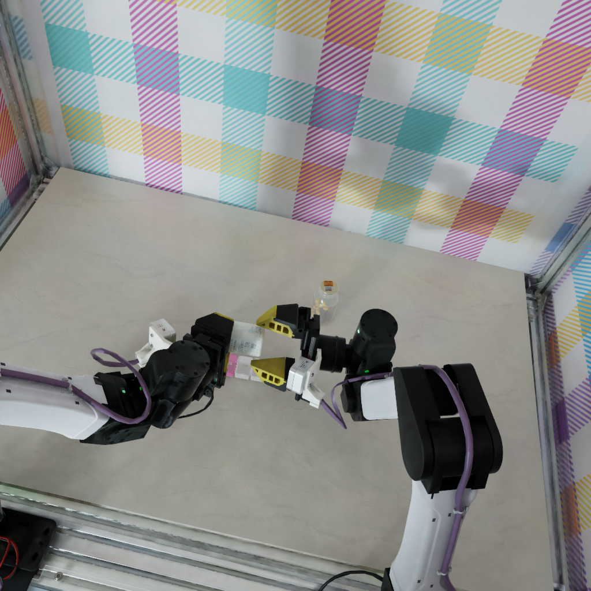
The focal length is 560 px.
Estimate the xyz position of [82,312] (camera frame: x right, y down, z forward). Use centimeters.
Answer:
(-40.8, 3.3, 107.3)

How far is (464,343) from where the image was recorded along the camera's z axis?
115.2cm

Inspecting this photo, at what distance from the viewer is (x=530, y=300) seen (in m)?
1.28

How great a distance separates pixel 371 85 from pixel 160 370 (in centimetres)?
65.8

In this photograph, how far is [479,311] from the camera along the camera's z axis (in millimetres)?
1208

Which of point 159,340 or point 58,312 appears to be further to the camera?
point 58,312

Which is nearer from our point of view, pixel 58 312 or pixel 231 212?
pixel 58 312

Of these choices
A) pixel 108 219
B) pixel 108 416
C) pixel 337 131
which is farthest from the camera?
pixel 108 219

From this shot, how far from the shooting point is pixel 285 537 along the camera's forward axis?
877 mm

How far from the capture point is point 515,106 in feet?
3.28

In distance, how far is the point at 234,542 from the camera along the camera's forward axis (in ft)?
2.89

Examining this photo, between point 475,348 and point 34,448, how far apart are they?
836mm

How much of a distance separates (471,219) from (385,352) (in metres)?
0.53

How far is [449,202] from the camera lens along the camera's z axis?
118.7 cm

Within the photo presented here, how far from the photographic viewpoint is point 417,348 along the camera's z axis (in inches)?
44.41

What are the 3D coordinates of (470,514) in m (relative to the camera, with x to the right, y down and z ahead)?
(0.291, 0.366, 0.938)

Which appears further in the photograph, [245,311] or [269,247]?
[269,247]

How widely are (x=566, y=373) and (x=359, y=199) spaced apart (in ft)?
1.83

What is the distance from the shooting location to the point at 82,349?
3.367 feet

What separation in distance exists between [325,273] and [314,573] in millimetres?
588

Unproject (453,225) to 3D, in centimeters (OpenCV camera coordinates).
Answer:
(34.6, -15.4, 123.3)

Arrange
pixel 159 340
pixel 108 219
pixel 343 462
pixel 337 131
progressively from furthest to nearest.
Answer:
pixel 108 219
pixel 337 131
pixel 343 462
pixel 159 340

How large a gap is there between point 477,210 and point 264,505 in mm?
735
